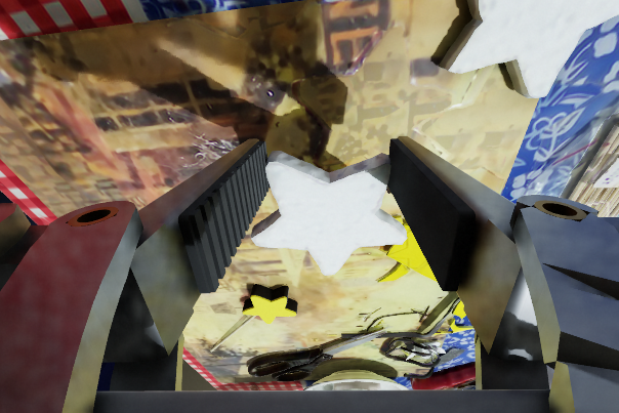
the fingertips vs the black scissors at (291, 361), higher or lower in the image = higher
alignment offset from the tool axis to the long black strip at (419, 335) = right: 0.104 meters / down: 0.239 meters
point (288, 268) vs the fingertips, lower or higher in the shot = lower
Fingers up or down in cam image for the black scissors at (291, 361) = down
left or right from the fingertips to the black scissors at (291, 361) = left
